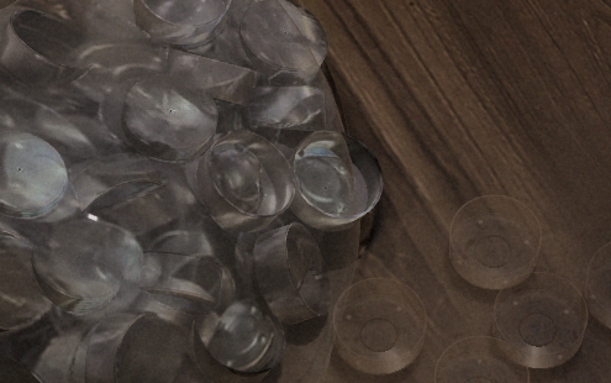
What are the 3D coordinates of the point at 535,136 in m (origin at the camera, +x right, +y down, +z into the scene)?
(0.096, -0.023, 0.987)

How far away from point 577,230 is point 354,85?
11.4 centimetres

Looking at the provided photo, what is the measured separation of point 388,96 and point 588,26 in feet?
0.31

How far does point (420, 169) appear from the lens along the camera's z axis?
0.98m

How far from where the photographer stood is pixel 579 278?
3.126 ft

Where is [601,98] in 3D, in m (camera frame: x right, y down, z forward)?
(0.125, -0.039, 0.997)

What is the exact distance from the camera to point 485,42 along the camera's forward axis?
1011 millimetres

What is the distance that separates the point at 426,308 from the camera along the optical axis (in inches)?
37.24

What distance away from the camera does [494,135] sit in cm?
98.7

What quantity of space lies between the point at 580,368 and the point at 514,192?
0.08m

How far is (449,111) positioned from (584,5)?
81 mm

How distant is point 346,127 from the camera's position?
977 mm

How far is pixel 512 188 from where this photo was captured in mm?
974

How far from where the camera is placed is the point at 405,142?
0.98 m

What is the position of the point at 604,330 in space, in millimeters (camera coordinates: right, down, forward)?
(119, 55, 941)

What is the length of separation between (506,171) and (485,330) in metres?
0.07

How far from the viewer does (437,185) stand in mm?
975

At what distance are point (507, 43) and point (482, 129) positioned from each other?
0.147 feet
